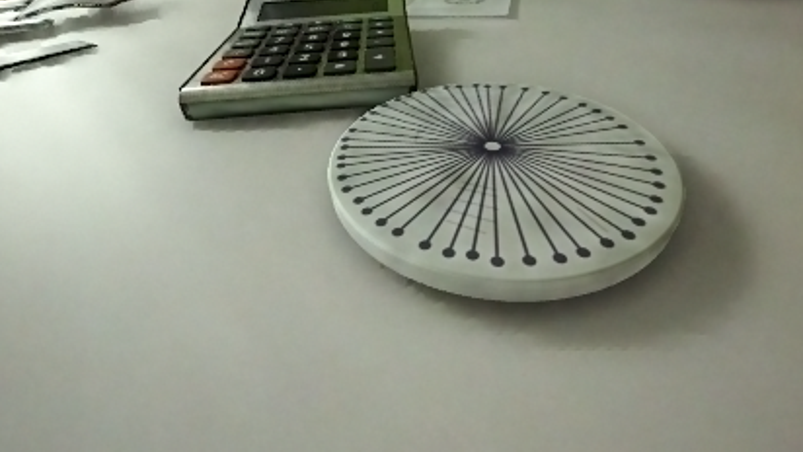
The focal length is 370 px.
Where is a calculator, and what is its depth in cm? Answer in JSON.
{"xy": [267, 63], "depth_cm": 17.0}
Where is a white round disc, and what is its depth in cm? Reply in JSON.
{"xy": [572, 168], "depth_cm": 10.3}
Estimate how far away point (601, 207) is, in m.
0.09
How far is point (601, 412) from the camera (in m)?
0.06
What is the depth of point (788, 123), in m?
0.13
